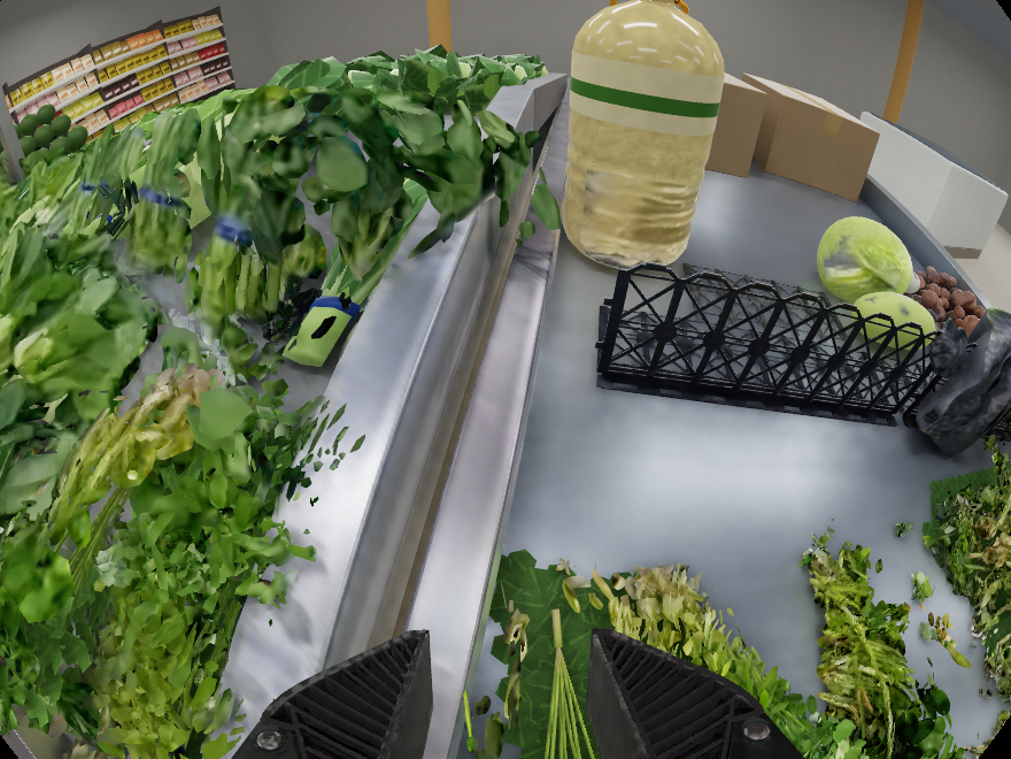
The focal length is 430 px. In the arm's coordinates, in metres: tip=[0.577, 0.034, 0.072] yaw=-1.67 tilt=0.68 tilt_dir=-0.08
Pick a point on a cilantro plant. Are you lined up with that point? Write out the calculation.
Cilantro plant: pixel (657, 596)
Spot straight below the gripper: (507, 677)
Offset right in the image ≈ 0.094 m
Offset up in the image ≈ 0.044 m
Image right, in the arm's axes = (cos(yaw), sin(yaw)) = (cos(-1.67), sin(-1.67)) = (-0.099, -0.995)
Image up, in the arm's axes = (-sin(yaw), cos(yaw)) = (0.995, -0.099)
Move = offset right * image right + offset up * image up = 0.094 * (-0.099, -0.995) + 0.044 * (0.995, -0.099) = (0.034, -0.098) m
New position = tip + move = (0.577, 0.034) + (0.034, -0.098) = (0.611, -0.064) m
Distance to move = sqrt(0.034^2 + (-0.098)^2) = 0.104 m
Lined up (within 0.02 m)? 0.104 >= 0.02, so no
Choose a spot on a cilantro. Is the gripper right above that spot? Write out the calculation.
Cilantro: pixel (178, 550)
Spot straight below the gripper: (507, 677)
Offset right in the image ≈ -0.145 m
Offset up in the image ≈ 0.030 m
Image right, in the arm's axes = (cos(yaw), sin(yaw)) = (cos(-1.67), sin(-1.67)) = (-0.099, -0.995)
Image up, in the arm's axes = (-sin(yaw), cos(yaw)) = (0.995, -0.099)
Move = offset right * image right + offset up * image up = -0.145 * (-0.099, -0.995) + 0.030 * (0.995, -0.099) = (0.044, 0.141) m
New position = tip + move = (0.577, 0.034) + (0.044, 0.141) = (0.621, 0.175) m
Distance to move = sqrt(0.044^2 + 0.141^2) = 0.148 m
Lined up (within 0.02 m)? 0.148 >= 0.02, so no
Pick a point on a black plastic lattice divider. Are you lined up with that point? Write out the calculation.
Black plastic lattice divider: pixel (692, 388)
Spot straight below the gripper: (507, 677)
Offset right in the image ≈ 0.172 m
Offset up in the image ≈ 0.225 m
Image right, in the arm's axes = (cos(yaw), sin(yaw)) = (cos(-1.67), sin(-1.67)) = (-0.099, -0.995)
Image up, in the arm's axes = (-sin(yaw), cos(yaw)) = (0.995, -0.099)
Move = offset right * image right + offset up * image up = 0.172 * (-0.099, -0.995) + 0.225 * (0.995, -0.099) = (0.207, -0.193) m
New position = tip + move = (0.577, 0.034) + (0.207, -0.193) = (0.784, -0.159) m
Distance to move = sqrt(0.207^2 + (-0.193)^2) = 0.283 m
Lined up (within 0.02 m)? 0.283 >= 0.02, so no
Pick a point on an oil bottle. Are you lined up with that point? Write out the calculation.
Oil bottle: pixel (674, 82)
Spot straight below the gripper: (507, 677)
Offset right in the image ≈ 0.160 m
Offset up in the image ≈ 0.393 m
Image right, in the arm's axes = (cos(yaw), sin(yaw)) = (cos(-1.67), sin(-1.67)) = (-0.099, -0.995)
Image up, in the arm's axes = (-sin(yaw), cos(yaw)) = (0.995, -0.099)
Move = offset right * image right + offset up * image up = 0.160 * (-0.099, -0.995) + 0.393 * (0.995, -0.099) = (0.375, -0.198) m
New position = tip + move = (0.577, 0.034) + (0.375, -0.198) = (0.952, -0.164) m
Distance to move = sqrt(0.375^2 + (-0.198)^2) = 0.424 m
Lined up (within 0.02 m)? 0.424 >= 0.02, so no
